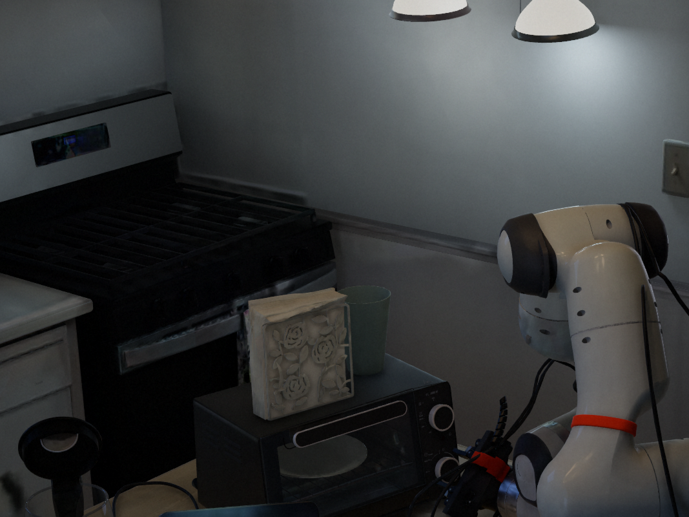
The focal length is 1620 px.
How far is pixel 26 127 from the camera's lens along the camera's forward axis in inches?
162.89

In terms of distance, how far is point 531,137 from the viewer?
3.81 meters

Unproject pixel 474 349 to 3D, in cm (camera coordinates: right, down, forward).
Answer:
(32.8, 23.1, 409.2)

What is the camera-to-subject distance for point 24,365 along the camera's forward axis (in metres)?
3.61

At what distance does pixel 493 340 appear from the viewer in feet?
13.26

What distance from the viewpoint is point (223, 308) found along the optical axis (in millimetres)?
3944

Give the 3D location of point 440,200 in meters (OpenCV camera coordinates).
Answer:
(0.241, -0.146, 4.046)

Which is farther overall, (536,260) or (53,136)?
(53,136)

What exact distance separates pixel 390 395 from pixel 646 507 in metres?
0.71

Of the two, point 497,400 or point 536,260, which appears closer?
point 536,260

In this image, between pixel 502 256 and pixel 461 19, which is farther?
pixel 461 19

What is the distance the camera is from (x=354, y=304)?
2.57 meters

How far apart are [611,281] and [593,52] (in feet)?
5.86

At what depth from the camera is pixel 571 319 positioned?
1959 millimetres

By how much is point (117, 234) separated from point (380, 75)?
79.2cm

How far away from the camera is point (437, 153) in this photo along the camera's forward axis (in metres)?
4.01

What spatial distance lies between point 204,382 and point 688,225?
121.9cm
